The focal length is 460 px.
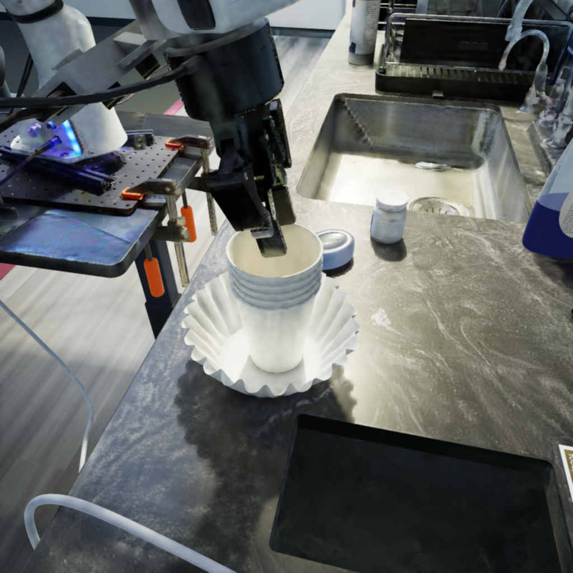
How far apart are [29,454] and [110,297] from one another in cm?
65.6

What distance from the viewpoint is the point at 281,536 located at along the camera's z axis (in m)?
0.886

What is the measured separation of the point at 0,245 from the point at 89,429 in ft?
1.134

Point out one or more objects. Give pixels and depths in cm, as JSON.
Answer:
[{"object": "white cable", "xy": [104, 515], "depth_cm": 36.0}, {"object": "sugar canister", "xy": [365, 23], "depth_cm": 124.0}]

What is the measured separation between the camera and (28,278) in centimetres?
189.1

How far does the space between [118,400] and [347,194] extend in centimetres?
95.7

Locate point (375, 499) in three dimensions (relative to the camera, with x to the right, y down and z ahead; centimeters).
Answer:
(14.3, 34.1, 73.9)

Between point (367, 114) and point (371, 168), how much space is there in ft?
0.459

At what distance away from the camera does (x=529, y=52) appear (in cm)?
103.3

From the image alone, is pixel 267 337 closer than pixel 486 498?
Yes

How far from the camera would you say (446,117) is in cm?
113.5

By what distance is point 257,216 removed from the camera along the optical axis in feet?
1.091

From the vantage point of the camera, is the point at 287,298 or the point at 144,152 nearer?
the point at 287,298

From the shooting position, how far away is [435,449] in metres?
0.447

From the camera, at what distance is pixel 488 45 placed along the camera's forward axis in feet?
3.414

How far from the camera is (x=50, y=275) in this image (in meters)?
1.907

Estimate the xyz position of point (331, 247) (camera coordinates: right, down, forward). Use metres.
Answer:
(0.060, -0.052, 0.619)

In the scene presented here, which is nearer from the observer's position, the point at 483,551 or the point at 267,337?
the point at 267,337
